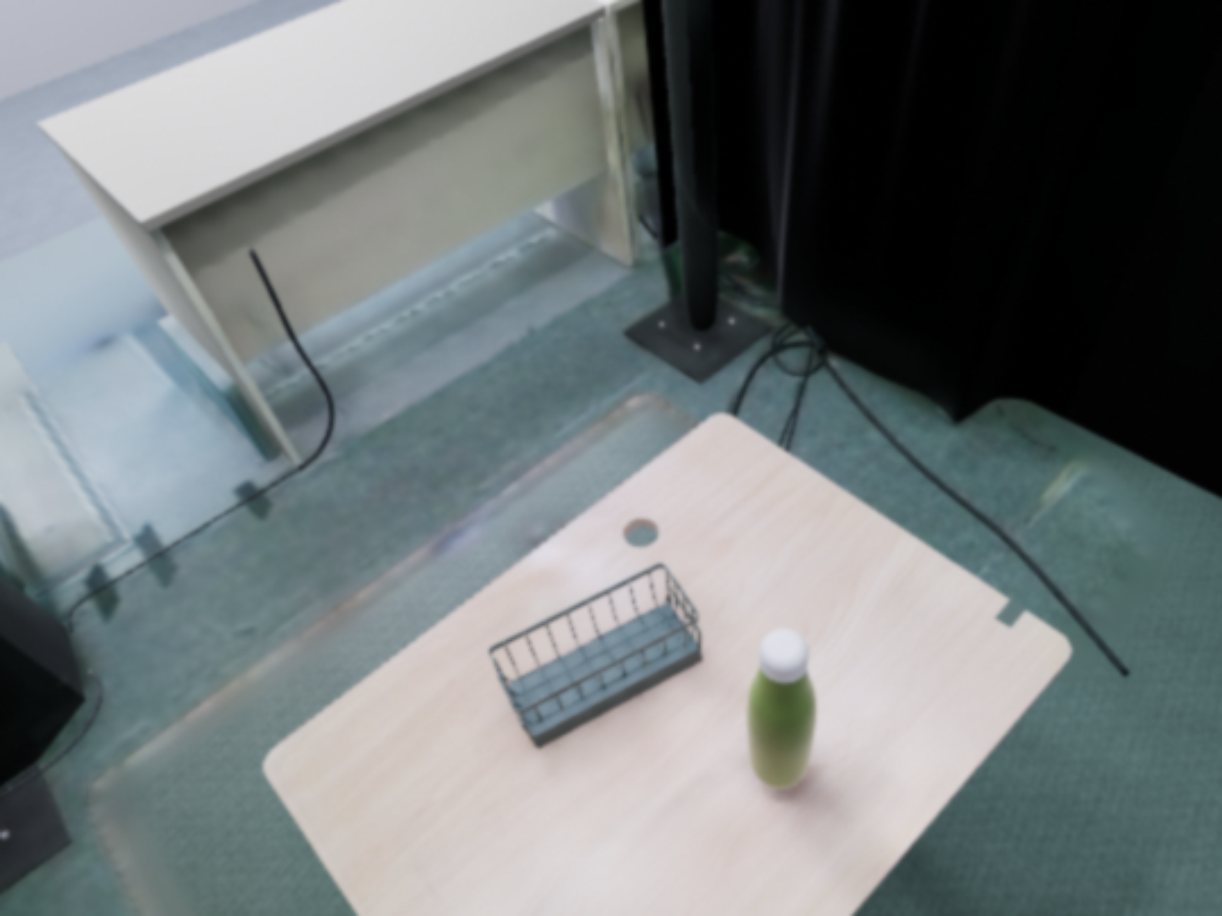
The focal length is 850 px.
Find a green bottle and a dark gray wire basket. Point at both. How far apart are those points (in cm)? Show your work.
Green bottle: pixel (769, 731), depth ≈ 82.0 cm
Dark gray wire basket: pixel (649, 663), depth ≈ 101.9 cm
Gap in the image plane ≈ 12.2 cm
Depth gap = 101.9 - 82.0 = 19.9 cm
Straight-line distance = sqrt(gap in the image plane^2 + depth gap^2) = sqrt(12.2^2 + 19.9^2) = 23.3 cm
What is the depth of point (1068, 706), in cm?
168.7
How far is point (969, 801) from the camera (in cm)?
158.9
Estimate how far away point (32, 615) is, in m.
1.852
